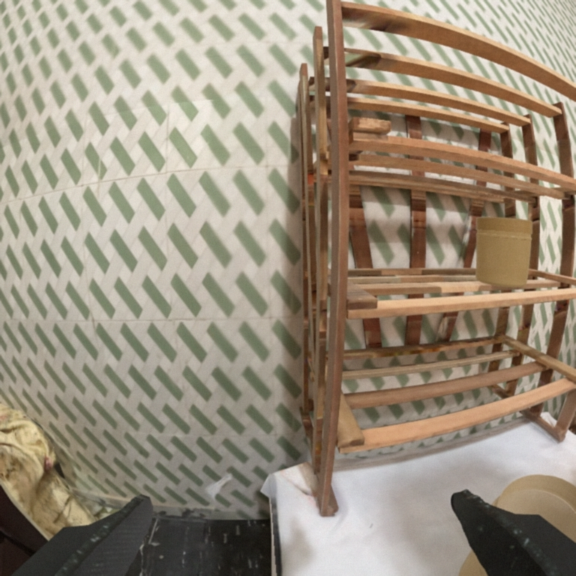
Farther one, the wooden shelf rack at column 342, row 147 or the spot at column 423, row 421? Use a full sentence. Comparing the spot at column 423, row 421 and the wooden shelf rack at column 342, row 147, the more distant object is the spot at column 423, row 421.
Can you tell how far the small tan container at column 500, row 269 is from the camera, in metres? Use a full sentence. The small tan container at column 500, row 269 has a depth from the camera of 0.383 metres.
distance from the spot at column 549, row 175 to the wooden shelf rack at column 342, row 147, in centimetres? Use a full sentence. The actual distance between the spot at column 549, row 175 and the wooden shelf rack at column 342, row 147 is close to 31.0 centimetres.
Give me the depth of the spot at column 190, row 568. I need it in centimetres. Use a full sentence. Relative to the camera, the spot at column 190, row 568 sits at a depth of 53.9 centimetres.
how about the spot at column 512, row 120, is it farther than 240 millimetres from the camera Yes
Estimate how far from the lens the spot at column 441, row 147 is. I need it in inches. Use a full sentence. The range from the camera to the spot at column 441, row 147 is 10.5 inches.
